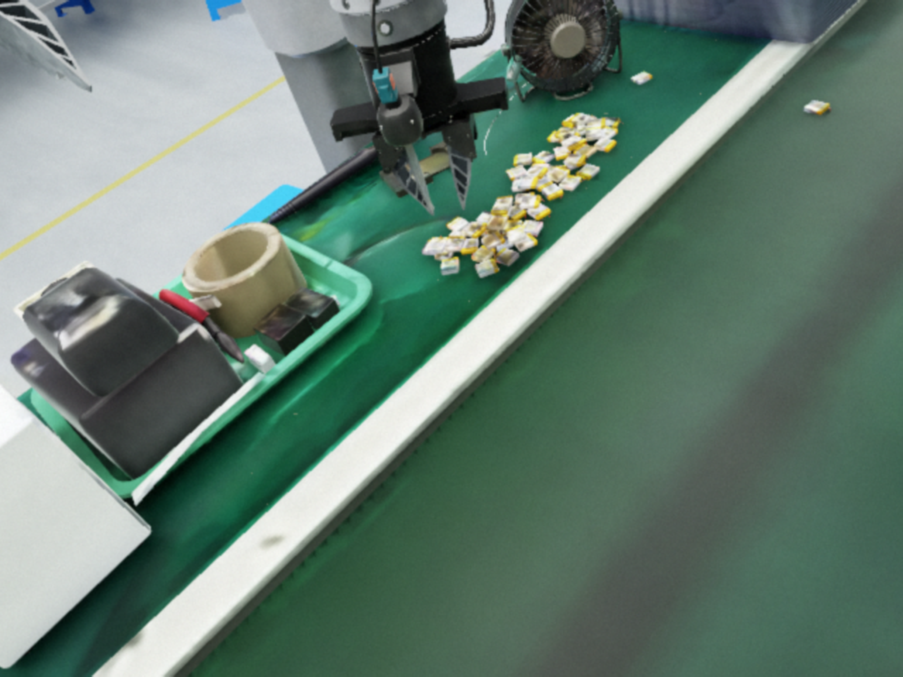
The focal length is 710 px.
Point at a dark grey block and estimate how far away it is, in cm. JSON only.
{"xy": [103, 353], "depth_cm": 50.4}
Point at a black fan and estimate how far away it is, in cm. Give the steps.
Position in the image: (563, 38)
Opposite edges: (501, 51), (622, 51)
Apparent size = 622 - 501 = 121 px
Physical size ≈ 14.2 cm
Depth = focal length * physical size / apparent size = 710 * 14.2 / 121 = 83.3 cm
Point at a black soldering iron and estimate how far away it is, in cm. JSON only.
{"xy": [326, 181], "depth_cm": 80.1}
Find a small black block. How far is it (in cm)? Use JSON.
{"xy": [316, 305], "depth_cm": 63.7}
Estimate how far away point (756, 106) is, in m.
0.738
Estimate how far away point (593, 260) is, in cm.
62.3
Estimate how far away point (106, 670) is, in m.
0.460
